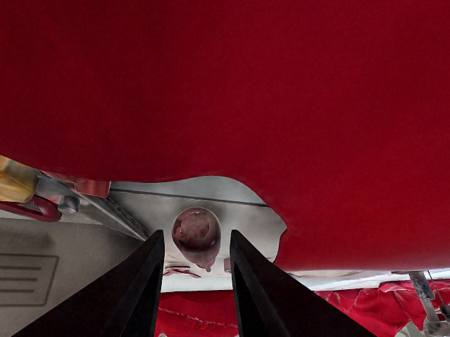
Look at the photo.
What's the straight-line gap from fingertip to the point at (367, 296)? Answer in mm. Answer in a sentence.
The gap between the jaw tips and the point at (367, 296) is about 411 millimeters.
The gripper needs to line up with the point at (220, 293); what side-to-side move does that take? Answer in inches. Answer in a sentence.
The side offset from the fingertips to the point at (220, 293) works out to 1.2 inches to the right.
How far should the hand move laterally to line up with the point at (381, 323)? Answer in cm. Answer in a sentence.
The left-right offset of the point at (381, 323) with respect to the end effector is 28.7 centimeters to the right.
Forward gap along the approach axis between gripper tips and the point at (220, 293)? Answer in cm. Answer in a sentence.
Along the tool axis, the point at (220, 293) sits beyond the tool tip by 14.6 centimeters.
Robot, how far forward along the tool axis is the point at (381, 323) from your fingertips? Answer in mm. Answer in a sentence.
Looking down the gripper's axis, the fingertips are behind the point at (381, 323) by 111 millimeters.
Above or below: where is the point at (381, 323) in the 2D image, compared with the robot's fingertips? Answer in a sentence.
In the 2D image, the point at (381, 323) is below the robot's fingertips.
